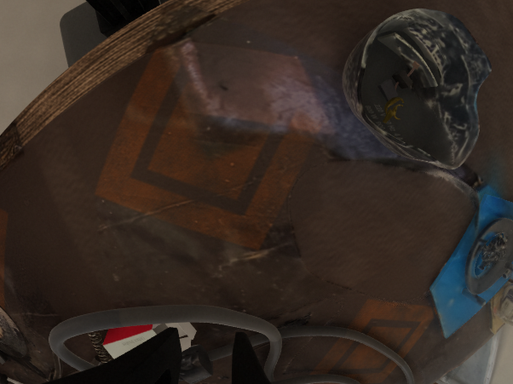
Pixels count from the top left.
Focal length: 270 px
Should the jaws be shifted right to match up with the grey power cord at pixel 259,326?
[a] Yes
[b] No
a
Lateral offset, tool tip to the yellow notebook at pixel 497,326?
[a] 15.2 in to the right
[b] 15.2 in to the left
a
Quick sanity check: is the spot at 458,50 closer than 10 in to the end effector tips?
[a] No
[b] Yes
b
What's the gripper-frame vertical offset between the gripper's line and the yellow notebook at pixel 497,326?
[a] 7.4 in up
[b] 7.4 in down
b
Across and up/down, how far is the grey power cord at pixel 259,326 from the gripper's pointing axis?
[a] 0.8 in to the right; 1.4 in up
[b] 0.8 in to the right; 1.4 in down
b
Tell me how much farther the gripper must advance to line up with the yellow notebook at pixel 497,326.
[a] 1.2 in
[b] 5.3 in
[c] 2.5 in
b
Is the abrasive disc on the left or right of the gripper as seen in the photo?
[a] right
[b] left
b
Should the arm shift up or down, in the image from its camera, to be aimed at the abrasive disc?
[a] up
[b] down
b
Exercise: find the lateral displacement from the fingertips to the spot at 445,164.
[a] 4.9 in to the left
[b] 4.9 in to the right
b
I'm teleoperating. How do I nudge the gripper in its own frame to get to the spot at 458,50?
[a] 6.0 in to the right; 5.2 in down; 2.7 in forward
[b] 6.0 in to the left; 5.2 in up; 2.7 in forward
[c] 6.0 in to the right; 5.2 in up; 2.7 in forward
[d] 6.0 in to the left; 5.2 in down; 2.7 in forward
c
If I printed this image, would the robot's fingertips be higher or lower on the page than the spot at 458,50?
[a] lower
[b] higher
a
